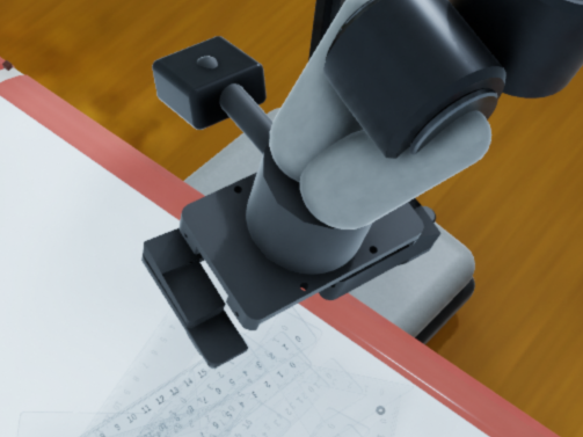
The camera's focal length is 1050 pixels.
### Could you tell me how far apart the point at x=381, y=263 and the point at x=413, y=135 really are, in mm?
~124 mm

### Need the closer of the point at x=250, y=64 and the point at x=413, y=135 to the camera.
The point at x=413, y=135

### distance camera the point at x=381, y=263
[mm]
~512 mm

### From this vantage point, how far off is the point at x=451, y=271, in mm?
~1729 mm

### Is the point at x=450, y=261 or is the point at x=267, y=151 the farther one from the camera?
The point at x=450, y=261

